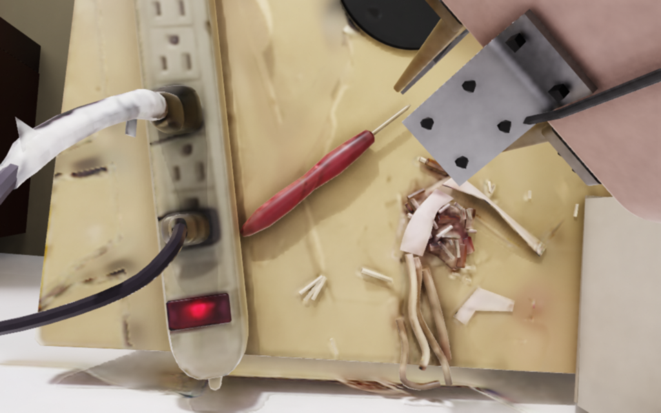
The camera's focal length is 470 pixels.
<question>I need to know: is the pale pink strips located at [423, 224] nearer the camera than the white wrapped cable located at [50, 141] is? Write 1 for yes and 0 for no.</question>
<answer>0</answer>
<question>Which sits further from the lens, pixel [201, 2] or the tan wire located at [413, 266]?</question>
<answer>the tan wire located at [413, 266]</answer>
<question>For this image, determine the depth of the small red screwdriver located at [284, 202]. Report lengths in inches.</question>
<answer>11.8 inches</answer>
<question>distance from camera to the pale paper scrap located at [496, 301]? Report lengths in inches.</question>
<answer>13.3 inches</answer>
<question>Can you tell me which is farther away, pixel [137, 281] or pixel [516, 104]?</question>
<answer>pixel [137, 281]</answer>
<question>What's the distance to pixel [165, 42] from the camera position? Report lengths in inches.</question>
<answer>10.6 inches</answer>
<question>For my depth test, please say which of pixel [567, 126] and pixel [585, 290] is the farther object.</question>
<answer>pixel [585, 290]</answer>
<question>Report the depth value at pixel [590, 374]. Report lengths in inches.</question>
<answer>13.1 inches</answer>
